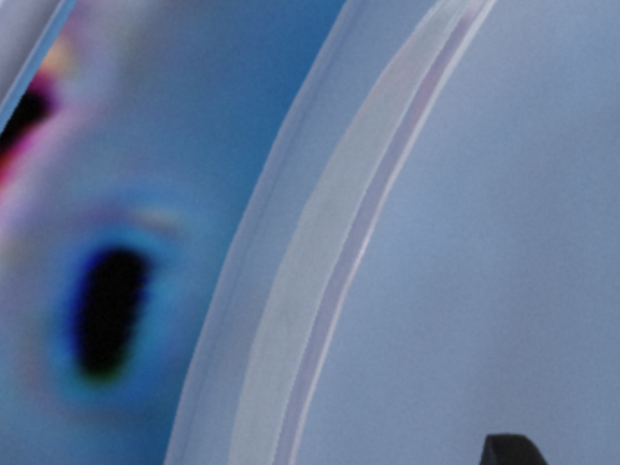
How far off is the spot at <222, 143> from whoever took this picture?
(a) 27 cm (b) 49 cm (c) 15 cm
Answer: c
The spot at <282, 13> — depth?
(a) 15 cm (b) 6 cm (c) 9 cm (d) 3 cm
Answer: a
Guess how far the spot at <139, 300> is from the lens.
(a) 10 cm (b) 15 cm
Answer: b
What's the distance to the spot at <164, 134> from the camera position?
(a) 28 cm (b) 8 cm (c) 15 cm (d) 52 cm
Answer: c
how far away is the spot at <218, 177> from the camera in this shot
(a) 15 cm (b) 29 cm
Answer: a
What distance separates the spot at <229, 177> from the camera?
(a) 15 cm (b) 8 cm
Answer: a
